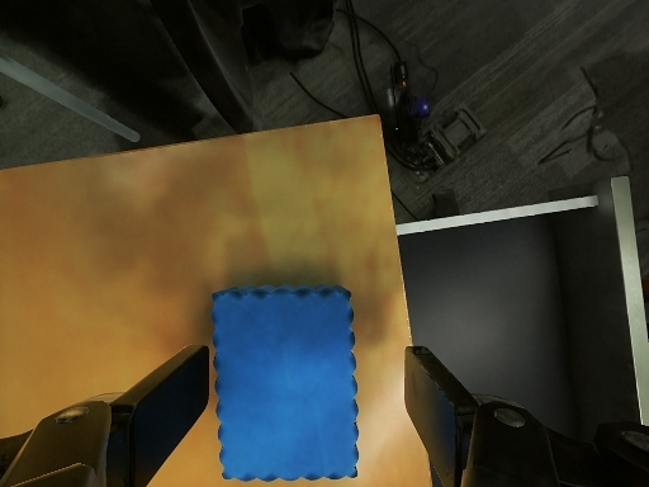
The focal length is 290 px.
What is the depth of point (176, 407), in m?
0.079
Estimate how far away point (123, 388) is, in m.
0.119
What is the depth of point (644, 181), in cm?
101.1
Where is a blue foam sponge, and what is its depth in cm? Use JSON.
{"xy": [256, 341], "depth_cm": 9.3}
